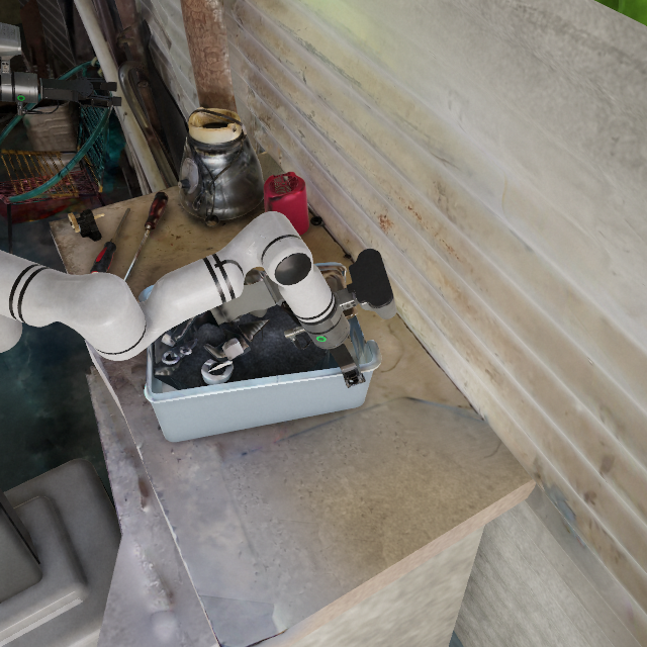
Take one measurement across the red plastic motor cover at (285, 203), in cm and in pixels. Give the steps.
Actual span ≈ 8.8 cm
Endpoints: (264, 205), (307, 202)
Span in the image = √((307 - 264)² + (205 - 202)²) = 43 px
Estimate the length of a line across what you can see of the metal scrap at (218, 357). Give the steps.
Actual span ≈ 9.0 cm
Endpoints: (203, 379), (237, 333)
Span in the image = √((237 - 203)² + (379 - 333)²) = 57 px
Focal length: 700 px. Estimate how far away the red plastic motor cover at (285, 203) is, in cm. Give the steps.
Depth = focal length × actual span / span in the image = 700 × 8.8 / 43 = 143.3 cm
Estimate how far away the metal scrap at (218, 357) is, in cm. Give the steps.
Depth = focal length × actual span / span in the image = 700 × 9.0 / 57 = 110.5 cm
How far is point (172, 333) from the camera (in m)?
1.175
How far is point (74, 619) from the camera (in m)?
1.570
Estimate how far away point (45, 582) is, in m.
1.588
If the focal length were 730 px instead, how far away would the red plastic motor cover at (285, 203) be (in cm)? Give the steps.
Depth = focal length × actual span / span in the image = 730 × 8.8 / 43 = 149.4 cm
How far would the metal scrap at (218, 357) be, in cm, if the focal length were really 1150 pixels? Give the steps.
Depth = focal length × actual span / span in the image = 1150 × 9.0 / 57 = 181.6 cm
